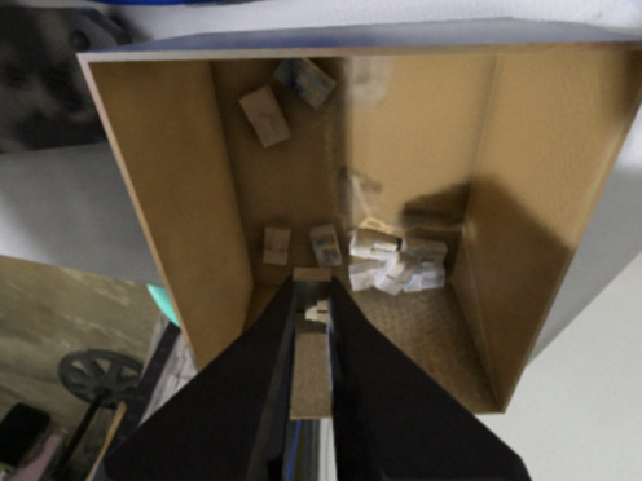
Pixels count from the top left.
The distance between the camera and the small rectangular block at (432, 257) comes out to 0.176 metres.
Relative to the camera, the surface at (470, 366) sits at a depth of 0.153 metres.
In the depth comparison of the surface at (309, 263) and the surface at (607, 47), the closer one is the surface at (607, 47).
